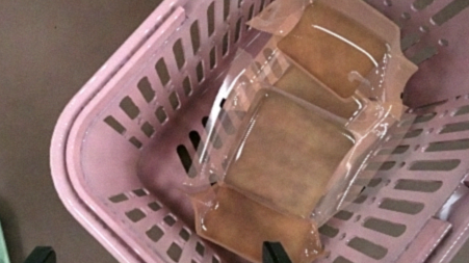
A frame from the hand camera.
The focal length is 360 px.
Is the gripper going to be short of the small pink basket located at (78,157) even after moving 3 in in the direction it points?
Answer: No
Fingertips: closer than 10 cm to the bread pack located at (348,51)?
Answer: No
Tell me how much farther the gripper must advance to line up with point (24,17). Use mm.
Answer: Around 242 mm
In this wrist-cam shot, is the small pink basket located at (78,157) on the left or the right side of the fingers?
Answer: Left
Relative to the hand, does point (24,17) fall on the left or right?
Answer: Left
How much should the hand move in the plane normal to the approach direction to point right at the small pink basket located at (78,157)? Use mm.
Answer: Left by 49 mm, then up by 33 mm
